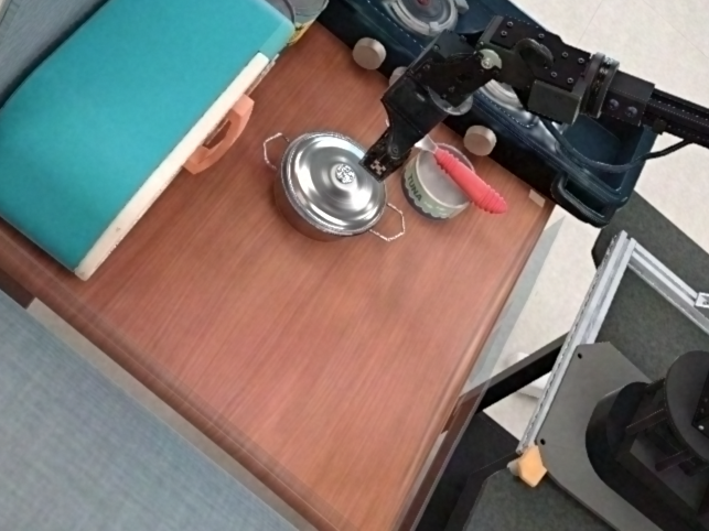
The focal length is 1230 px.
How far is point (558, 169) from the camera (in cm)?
116.8
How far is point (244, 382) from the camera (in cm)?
93.6
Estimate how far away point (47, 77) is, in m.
0.79
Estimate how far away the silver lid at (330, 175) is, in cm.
104.2
